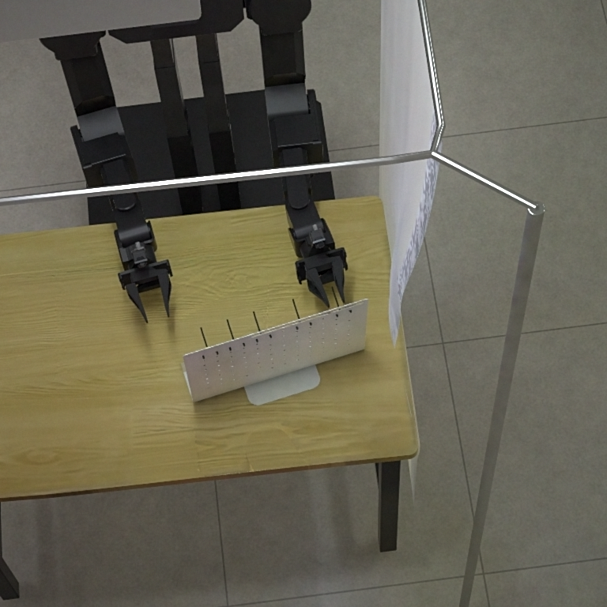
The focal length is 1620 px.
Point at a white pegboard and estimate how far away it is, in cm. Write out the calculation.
Position in the image: (346, 340)
Opposite edges: (186, 380), (366, 323)
Size in pixels = sqrt((366 - 186)^2 + (380 - 323)^2) = 189 px
True size: about 36.0 cm
Distance from the camera = focal length * true size / size in pixels = 1620 * 36.0 / 189 = 308.6 cm
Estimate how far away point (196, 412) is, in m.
3.189
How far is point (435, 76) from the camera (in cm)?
218.9
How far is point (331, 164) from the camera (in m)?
2.131
